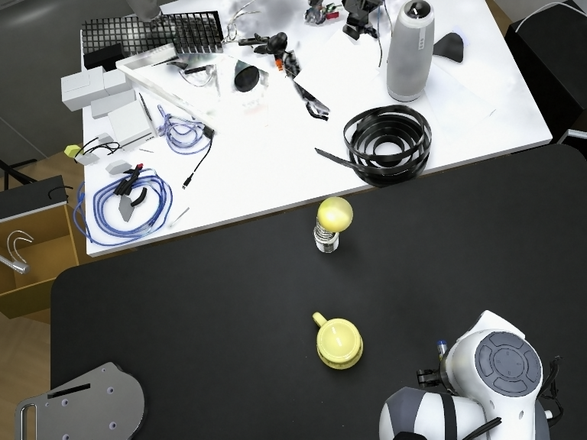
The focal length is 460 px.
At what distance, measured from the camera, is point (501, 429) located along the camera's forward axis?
1.610ft

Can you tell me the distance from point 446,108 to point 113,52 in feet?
3.15

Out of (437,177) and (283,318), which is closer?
(283,318)

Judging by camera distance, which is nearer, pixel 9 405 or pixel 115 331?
pixel 115 331

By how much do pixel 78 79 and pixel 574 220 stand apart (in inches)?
53.04

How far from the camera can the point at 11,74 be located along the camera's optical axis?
1744mm

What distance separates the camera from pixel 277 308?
3.320ft

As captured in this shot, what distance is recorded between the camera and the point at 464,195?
106.0 centimetres

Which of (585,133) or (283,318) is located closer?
(283,318)

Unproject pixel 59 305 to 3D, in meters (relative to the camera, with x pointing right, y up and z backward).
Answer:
(-0.556, -0.202, -1.080)

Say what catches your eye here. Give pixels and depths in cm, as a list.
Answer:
- grey speaker (413, 77): 111.0 cm
- black rectangular grid (121, 32): 142.5 cm
- lavender cable coil (167, 132): 125.3 cm
- metal plate (63, 417): 95.8 cm
- yellow enamel mug (343, 348): 87.9 cm
- black strap roll (417, 132): 114.6 cm

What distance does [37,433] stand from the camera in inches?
37.49

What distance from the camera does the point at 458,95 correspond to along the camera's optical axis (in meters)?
1.19

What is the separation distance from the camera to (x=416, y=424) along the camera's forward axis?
1.668 feet

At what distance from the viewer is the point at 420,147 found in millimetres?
1111

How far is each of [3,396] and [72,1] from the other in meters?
1.50

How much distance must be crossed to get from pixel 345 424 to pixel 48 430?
2.032 ft

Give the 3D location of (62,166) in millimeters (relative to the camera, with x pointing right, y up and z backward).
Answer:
(-1094, 255, -2153)
